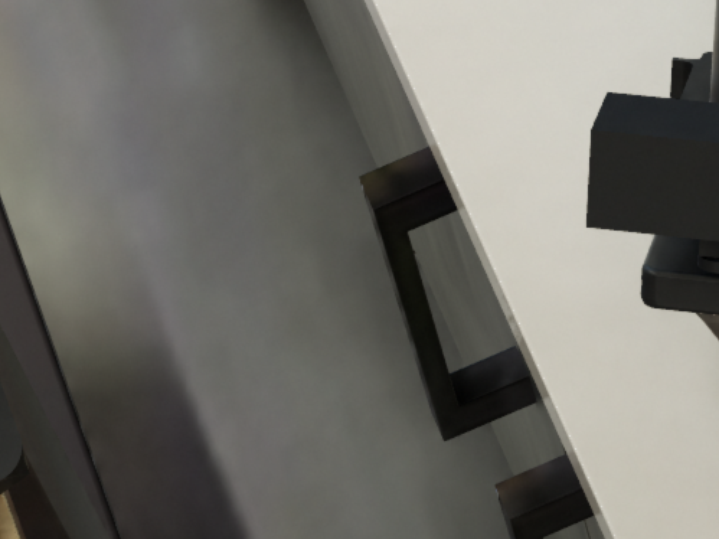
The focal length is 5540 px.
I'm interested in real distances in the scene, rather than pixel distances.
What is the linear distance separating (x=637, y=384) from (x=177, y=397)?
953 millimetres

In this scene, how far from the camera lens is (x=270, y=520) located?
7.901ft

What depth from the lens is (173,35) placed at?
249.3cm

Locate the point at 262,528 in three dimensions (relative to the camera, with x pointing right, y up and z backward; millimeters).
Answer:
(-42, -112, -2408)

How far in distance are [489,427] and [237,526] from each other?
0.118 metres

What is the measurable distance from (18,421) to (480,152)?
0.862 feet

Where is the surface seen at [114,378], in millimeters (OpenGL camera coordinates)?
(-108, -48, -2440)

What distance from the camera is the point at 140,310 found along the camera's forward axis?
244.9 cm

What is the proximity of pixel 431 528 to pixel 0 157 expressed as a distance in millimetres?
265

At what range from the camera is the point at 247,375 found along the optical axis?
2433 mm

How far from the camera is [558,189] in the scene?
1516 millimetres

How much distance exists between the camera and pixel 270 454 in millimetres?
2419

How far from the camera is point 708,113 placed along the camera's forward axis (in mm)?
1318

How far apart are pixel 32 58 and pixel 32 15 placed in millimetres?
21

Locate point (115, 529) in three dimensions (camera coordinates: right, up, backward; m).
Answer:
(-0.100, -0.107, -2.282)

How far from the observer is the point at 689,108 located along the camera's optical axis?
51.98 inches

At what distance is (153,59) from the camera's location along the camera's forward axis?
2490 mm
